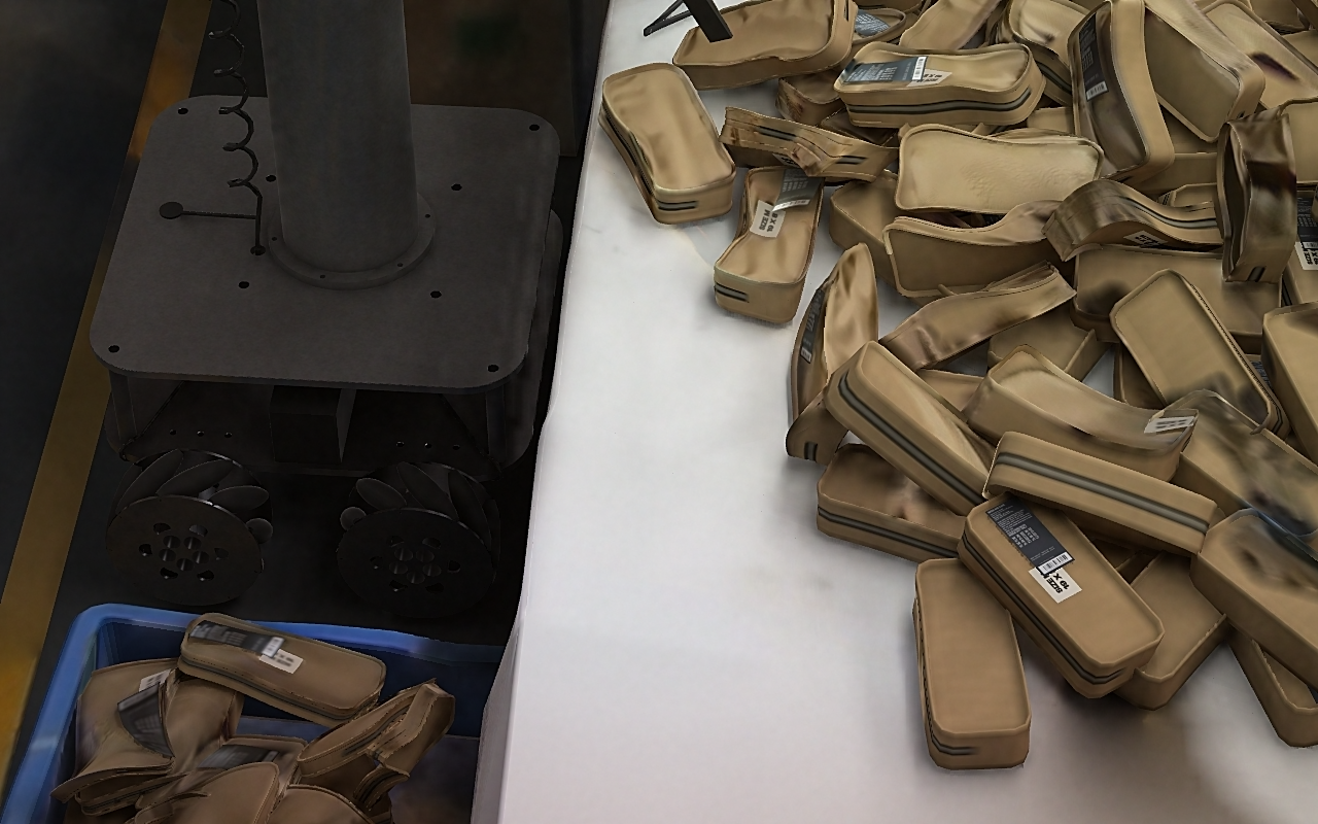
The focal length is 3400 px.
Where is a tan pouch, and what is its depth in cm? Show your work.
Position in the image: (891, 79)
Edge pixels: (834, 84), (1044, 87)
Size in the image = √((1044 − 834)² + (87 − 84)²) = 210 px
True size ≈ 20.3 cm
Distance = focal length × true size / size in the image = 3400 × 20.3 / 210 = 328.7 cm
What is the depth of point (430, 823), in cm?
320.8
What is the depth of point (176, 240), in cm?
390.4
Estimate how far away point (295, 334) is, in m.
3.788
